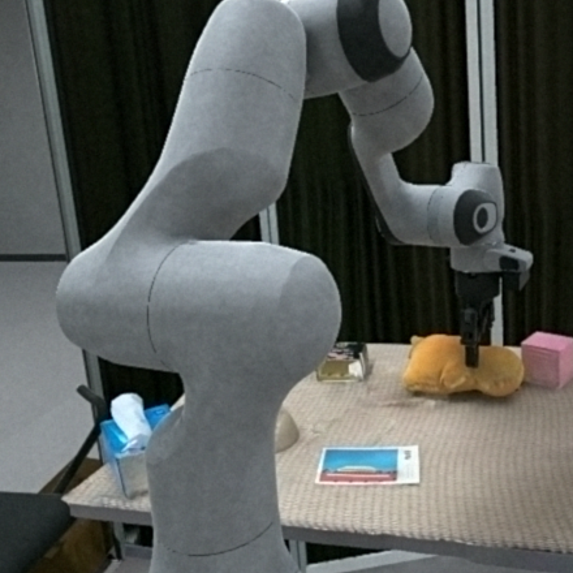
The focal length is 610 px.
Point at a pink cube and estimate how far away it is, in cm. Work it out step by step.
Location: (546, 360)
Endpoints: (546, 386), (548, 333)
Apparent span = √((548 − 546)² + (386 − 333)²) = 53 px
Real span ≈ 9.8 cm
Distance = focal length × real span ÷ apparent span = 610 × 9.8 ÷ 53 = 112.8 cm
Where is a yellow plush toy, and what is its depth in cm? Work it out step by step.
Location: (504, 369)
Endpoints: (409, 363), (523, 366)
Apparent span = √((523 − 409)² + (366 − 363)²) = 114 px
Real span ≈ 19.5 cm
Distance = focal length × real span ÷ apparent span = 610 × 19.5 ÷ 114 = 104.3 cm
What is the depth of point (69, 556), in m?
1.609
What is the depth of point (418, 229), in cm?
93.9
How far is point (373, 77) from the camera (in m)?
0.621
